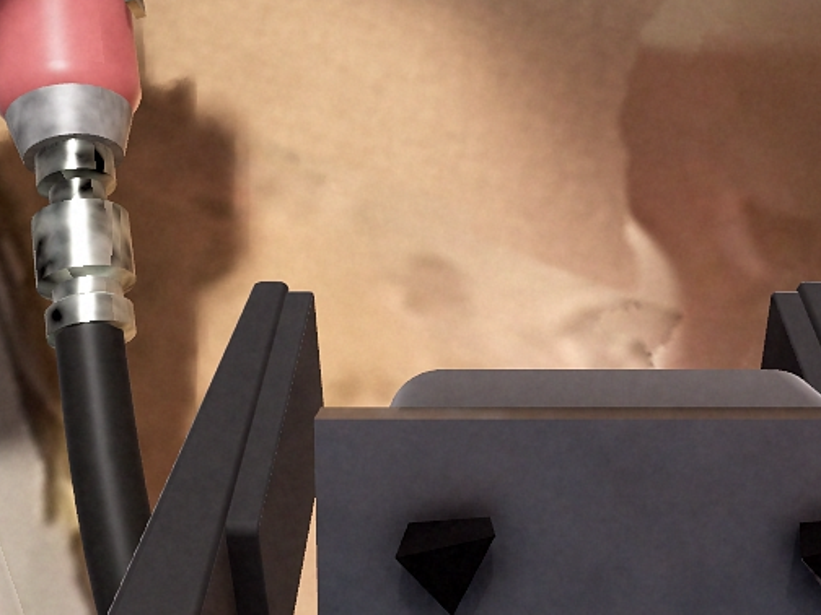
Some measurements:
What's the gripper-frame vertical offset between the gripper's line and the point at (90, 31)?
up: 0.010 m
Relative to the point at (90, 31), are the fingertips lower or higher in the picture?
lower
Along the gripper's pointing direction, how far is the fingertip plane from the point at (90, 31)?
~0.092 m
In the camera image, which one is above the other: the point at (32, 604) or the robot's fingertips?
the robot's fingertips
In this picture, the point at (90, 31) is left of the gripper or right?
left
